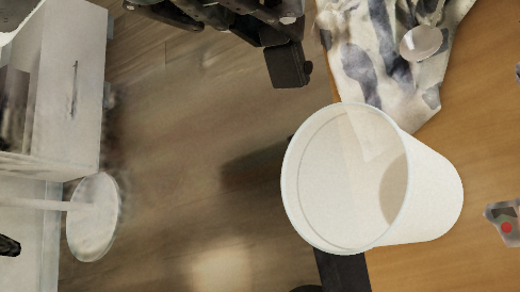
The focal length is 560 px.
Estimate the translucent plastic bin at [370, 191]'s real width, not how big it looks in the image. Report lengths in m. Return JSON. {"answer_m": 0.147}
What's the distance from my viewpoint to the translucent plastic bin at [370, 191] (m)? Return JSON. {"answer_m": 0.541}
